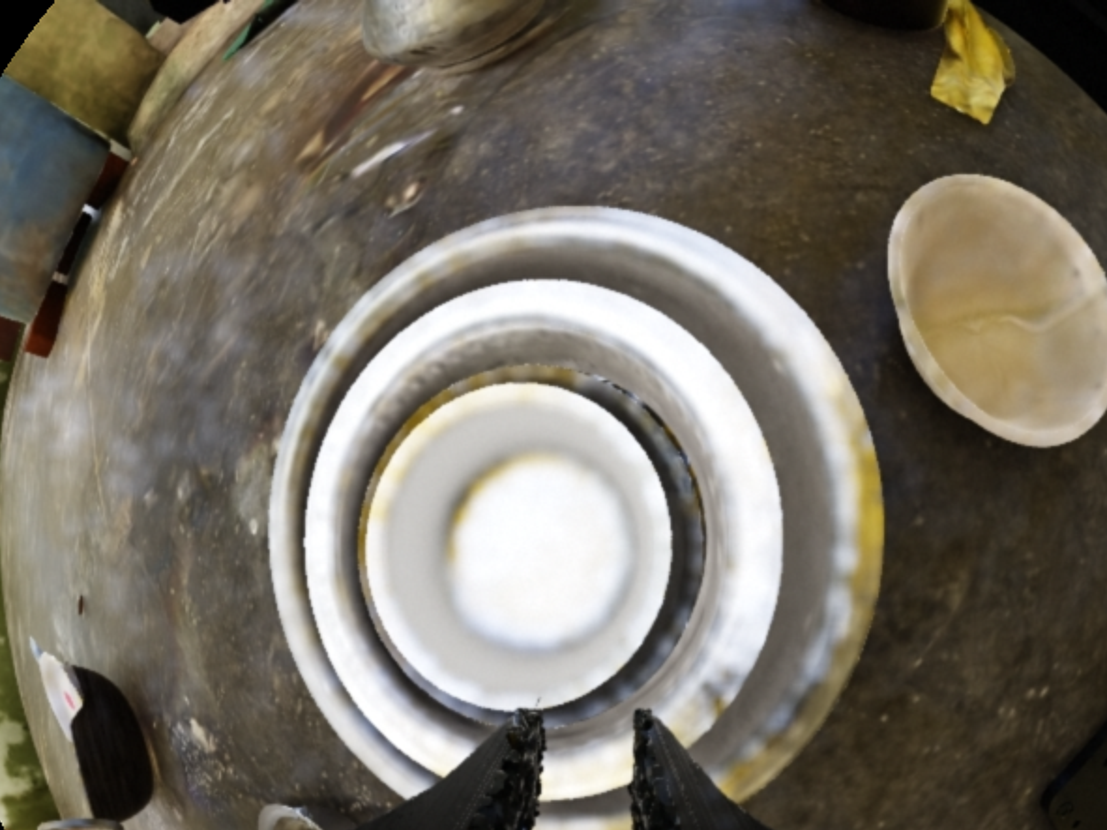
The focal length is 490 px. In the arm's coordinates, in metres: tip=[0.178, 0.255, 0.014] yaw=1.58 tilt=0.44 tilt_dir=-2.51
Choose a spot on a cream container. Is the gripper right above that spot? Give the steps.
Cream container: pixel (1014, 321)
Where the gripper would land: (645, 659)
Gap right in the picture ≈ 0.170 m
Gap up in the picture ≈ 0.132 m
Picture right, in the arm's axes = (cos(yaw), sin(yaw)) = (cos(1.58), sin(1.58)) = (-0.009, 1.000)
Picture up, in the arm's axes = (-sin(yaw), cos(yaw)) = (-1.000, -0.009)
Move = gap right × picture right + gap up × picture up = 0.170 × (-0.009, 1.000) + 0.132 × (-1.000, -0.009) = (-0.134, 0.169) m
Goal = tip + move = (0.178, 0.255) + (-0.134, 0.169) = (0.044, 0.424) m
Distance to move = √((-0.134)² + 0.169²) = 0.216 m
Lined up (within 0.02 m)? 0.216 ≥ 0.02, so no
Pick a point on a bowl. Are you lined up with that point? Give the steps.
Bowl: pixel (313, 814)
Where the gripper would land: (645, 659)
Gap right in the picture ≈ -0.199 m
Gap up in the picture ≈ -0.150 m
Picture right, in the arm's axes = (cos(yaw), sin(yaw)) = (cos(1.58), sin(1.58)) = (-0.009, 1.000)
Picture up, in the arm's axes = (-sin(yaw), cos(yaw)) = (-1.000, -0.009)
Move = gap right × picture right + gap up × picture up = -0.199 × (-0.009, 1.000) + (-0.150) × (-1.000, -0.009) = (0.152, -0.198) m
Goal = tip + move = (0.178, 0.255) + (0.152, -0.198) = (0.330, 0.057) m
Distance to move = √(0.152² + (-0.198)²) = 0.250 m
Lined up (within 0.02 m)? 0.250 ≥ 0.02, so no
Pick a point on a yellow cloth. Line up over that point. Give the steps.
Yellow cloth: pixel (971, 85)
Where the gripper would land: (645, 659)
Gap right in the picture ≈ 0.210 m
Gap up in the picture ≈ 0.306 m
Picture right, in the arm's axes = (cos(yaw), sin(yaw)) = (cos(1.58), sin(1.58)) = (-0.009, 1.000)
Picture up, in the arm's axes = (-sin(yaw), cos(yaw)) = (-1.000, -0.009)
Move = gap right × picture right + gap up × picture up = 0.210 × (-0.009, 1.000) + 0.306 × (-1.000, -0.009) = (-0.308, 0.207) m
Goal = tip + move = (0.178, 0.255) + (-0.308, 0.207) = (-0.130, 0.462) m
Distance to move = √((-0.308)² + 0.207²) = 0.371 m
Lined up before moving (within 0.02 m)? 0.371 ≥ 0.02, so no
